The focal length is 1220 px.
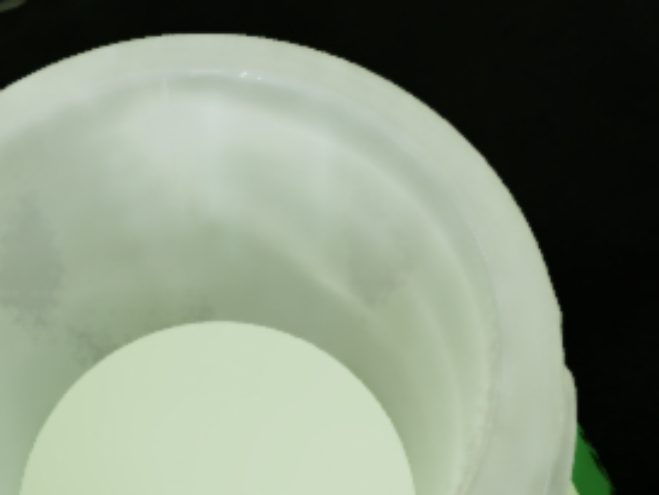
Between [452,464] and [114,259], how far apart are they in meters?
0.019

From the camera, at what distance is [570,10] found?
131 millimetres

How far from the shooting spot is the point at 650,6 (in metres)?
0.130

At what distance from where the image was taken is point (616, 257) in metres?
0.153

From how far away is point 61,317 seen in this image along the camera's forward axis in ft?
0.193

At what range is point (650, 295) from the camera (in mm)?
157

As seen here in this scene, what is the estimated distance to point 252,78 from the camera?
46 mm

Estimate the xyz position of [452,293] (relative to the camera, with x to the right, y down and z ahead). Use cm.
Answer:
(0.5, 0.2, 4.8)

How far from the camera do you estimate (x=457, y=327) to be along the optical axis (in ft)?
0.160

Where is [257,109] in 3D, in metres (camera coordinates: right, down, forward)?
(-0.003, -0.005, 0.048)

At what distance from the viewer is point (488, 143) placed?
0.474 feet

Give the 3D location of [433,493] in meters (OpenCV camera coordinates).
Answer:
(0.005, 0.011, 0.057)

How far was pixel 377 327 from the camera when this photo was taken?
59 mm
